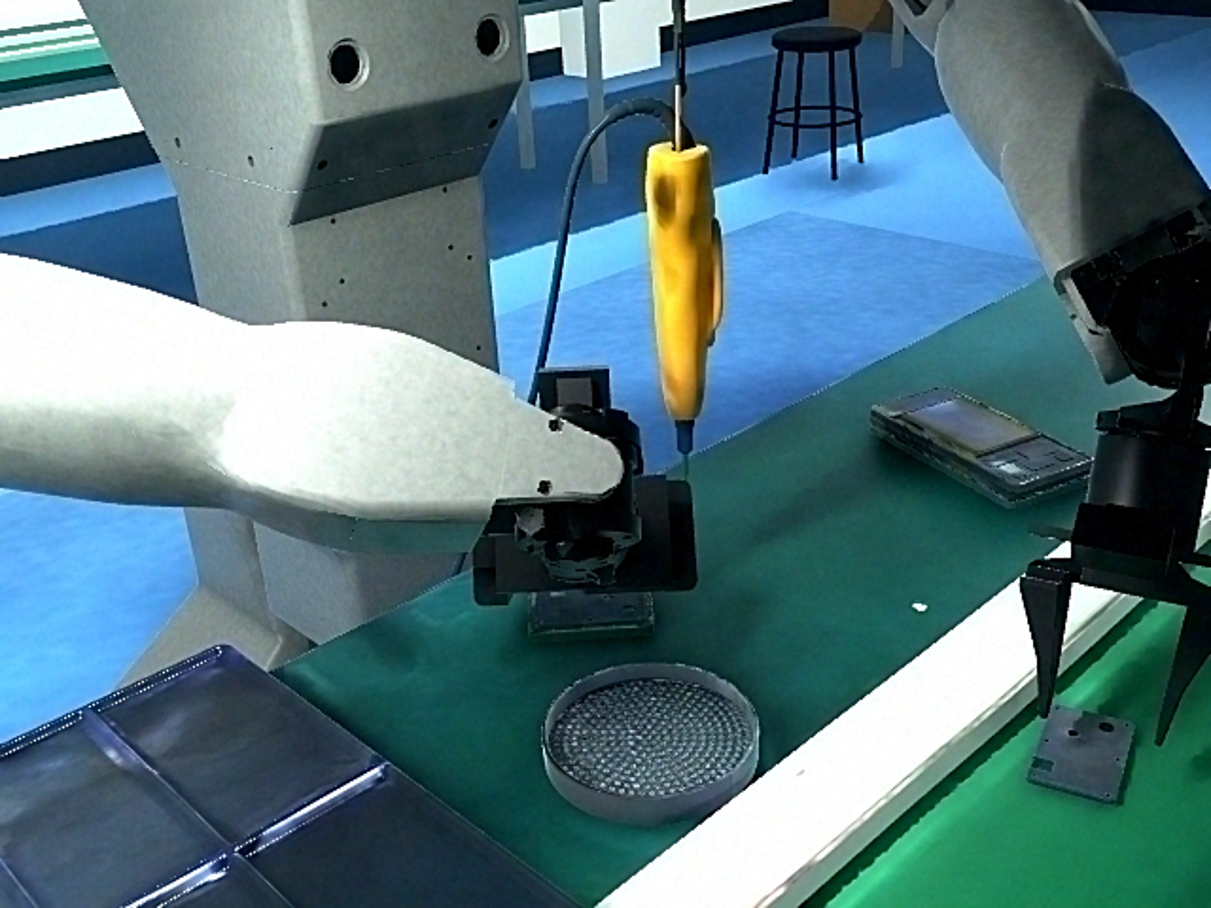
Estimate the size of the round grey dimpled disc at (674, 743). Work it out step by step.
Physical size: about 11.8 cm
Opposite edges: (543, 743), (758, 743)
Apparent size = 758 - 543 = 215 px
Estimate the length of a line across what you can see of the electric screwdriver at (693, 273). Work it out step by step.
Physical size: about 4.2 cm
Opposite edges: (653, 276), (722, 271)
Apparent size = sqrt((722 - 653)^2 + (276 - 271)^2) = 69 px
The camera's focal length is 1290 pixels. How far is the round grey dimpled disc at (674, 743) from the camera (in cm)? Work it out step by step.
Distance = focal length * physical size / apparent size = 1290 * 11.8 / 215 = 70.8 cm
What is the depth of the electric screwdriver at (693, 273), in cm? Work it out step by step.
Distance = focal length * physical size / apparent size = 1290 * 4.2 / 69 = 78.5 cm
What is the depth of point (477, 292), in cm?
103.8
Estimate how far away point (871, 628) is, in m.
0.815
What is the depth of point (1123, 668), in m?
0.769
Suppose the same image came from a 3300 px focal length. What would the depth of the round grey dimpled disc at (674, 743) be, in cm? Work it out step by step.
Distance = focal length * physical size / apparent size = 3300 * 11.8 / 215 = 181.1 cm
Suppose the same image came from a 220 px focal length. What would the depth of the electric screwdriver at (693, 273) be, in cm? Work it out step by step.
Distance = focal length * physical size / apparent size = 220 * 4.2 / 69 = 13.4 cm
